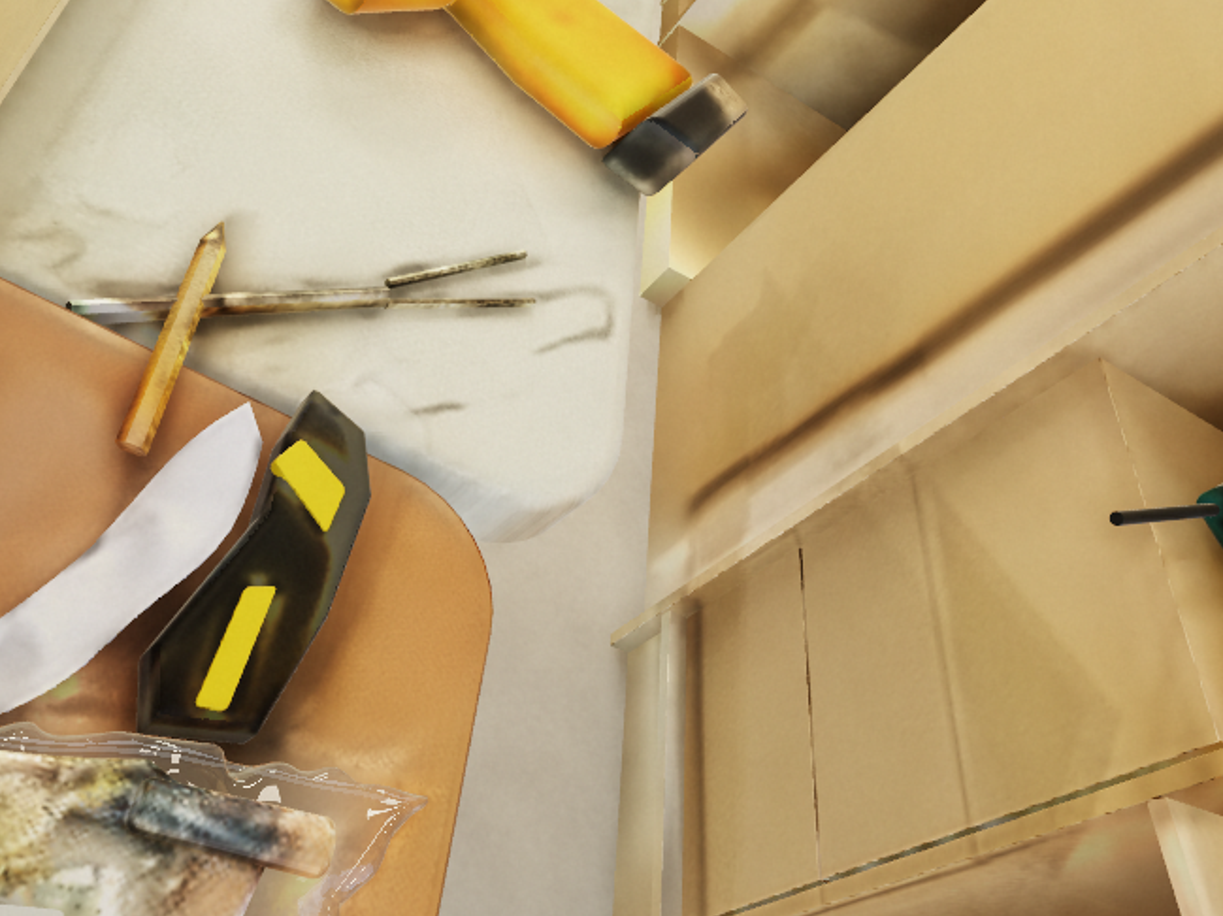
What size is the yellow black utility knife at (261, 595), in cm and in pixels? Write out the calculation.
True size ≈ 11.3 cm
Edges: (173, 736), (365, 431)
Size in pixels = √((365 − 173)² + (736 − 431)²) = 360 px
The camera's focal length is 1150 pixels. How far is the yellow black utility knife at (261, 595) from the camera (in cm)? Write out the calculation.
Depth = focal length × true size / size in pixels = 1150 × 11.3 / 360 = 36.1 cm
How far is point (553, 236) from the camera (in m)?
0.56
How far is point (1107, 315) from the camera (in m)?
0.97
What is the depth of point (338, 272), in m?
0.47
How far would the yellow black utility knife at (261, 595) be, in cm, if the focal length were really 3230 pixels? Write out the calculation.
Depth = focal length × true size / size in pixels = 3230 × 11.3 / 360 = 101.4 cm
